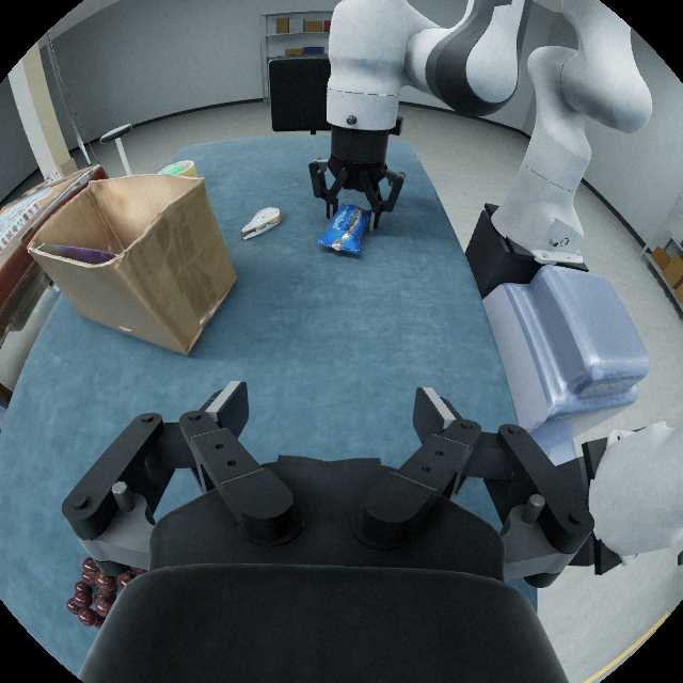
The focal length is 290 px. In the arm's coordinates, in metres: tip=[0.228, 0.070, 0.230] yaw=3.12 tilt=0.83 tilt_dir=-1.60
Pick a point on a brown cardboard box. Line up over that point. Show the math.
Brown cardboard box: at (156, 260)
Where the gripper would land: (329, 451)
Error right in the picture ~ -0.158 m
Error up in the picture ~ 0.119 m
Picture right, in the arm's axes = (cos(yaw), sin(yaw)) = (cos(3.12), sin(3.12)) = (-1.000, 0.022)
Picture up, in the arm's axes = (-sin(yaw), cos(yaw)) = (-0.022, -1.000)
Move = error right * picture right + error up * picture up = -0.158 * (-1.000, 0.022) + 0.119 * (-0.022, -1.000) = (0.155, -0.122) m
Goal = tip + move = (0.228, 0.070) + (0.155, -0.122) = (0.383, -0.052) m
Length of the move = sqrt(0.155**2 + (-0.122)**2) = 0.197 m
Lined up already (within 0.02 m)? 0.197 >= 0.02, so no
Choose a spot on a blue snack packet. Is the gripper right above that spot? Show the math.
Blue snack packet: at (355, 221)
Where the gripper would land: (329, 451)
Error right in the picture ~ 0.027 m
Error up in the picture ~ 0.308 m
Picture right, in the arm's axes = (cos(yaw), sin(yaw)) = (cos(3.12), sin(3.12)) = (-1.000, 0.022)
Picture up, in the arm's axes = (-sin(yaw), cos(yaw)) = (-0.022, -1.000)
Move = error right * picture right + error up * picture up = 0.027 * (-1.000, 0.022) + 0.308 * (-0.022, -1.000) = (-0.034, -0.307) m
Goal = tip + move = (0.228, 0.070) + (-0.034, -0.307) = (0.194, -0.237) m
Length of the move = sqrt((-0.034)**2 + (-0.307)**2) = 0.309 m
Lined up (within 0.02 m)? 0.309 >= 0.02, so no
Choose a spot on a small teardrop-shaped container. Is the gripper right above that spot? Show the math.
Small teardrop-shaped container: at (263, 220)
Where the gripper would land: (329, 451)
Error right in the picture ~ -0.118 m
Error up in the picture ~ 0.340 m
Picture right, in the arm's axes = (cos(yaw), sin(yaw)) = (cos(3.12), sin(3.12)) = (-1.000, 0.022)
Picture up, in the arm's axes = (-sin(yaw), cos(yaw)) = (-0.022, -1.000)
Move = error right * picture right + error up * picture up = -0.118 * (-1.000, 0.022) + 0.340 * (-0.022, -1.000) = (0.111, -0.343) m
Goal = tip + move = (0.228, 0.070) + (0.111, -0.343) = (0.339, -0.273) m
Length of the move = sqrt(0.111**2 + (-0.343)**2) = 0.361 m
Lined up (within 0.02 m)? 0.361 >= 0.02, so no
